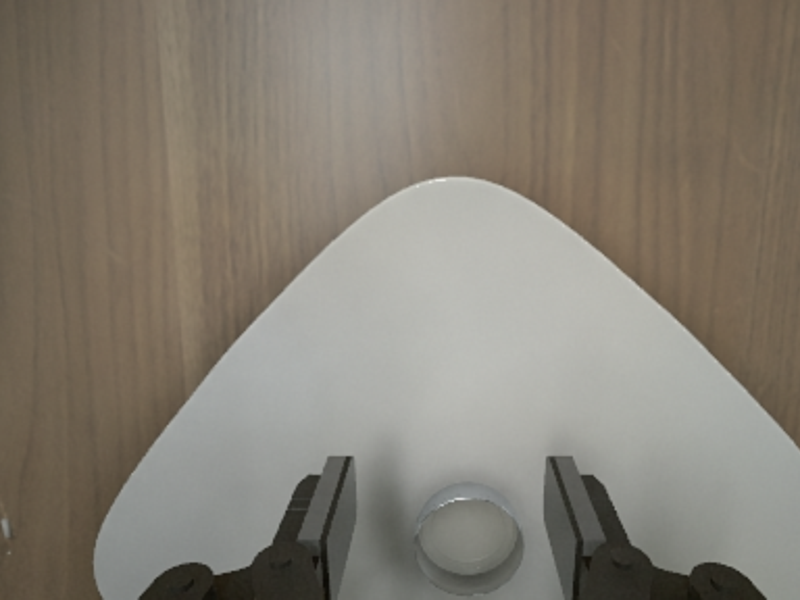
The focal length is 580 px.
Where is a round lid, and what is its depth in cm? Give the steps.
Position in the image: (451, 532)
Opposite edges: (415, 538), (522, 538)
Size in pixels = 522 − 415 = 107 px
True size ≈ 4.0 cm
Depth = focal length × true size / size in pixels = 580 × 4.0 / 107 = 21.7 cm
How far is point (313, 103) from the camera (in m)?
0.193
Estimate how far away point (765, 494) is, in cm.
20.1
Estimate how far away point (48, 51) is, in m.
0.190
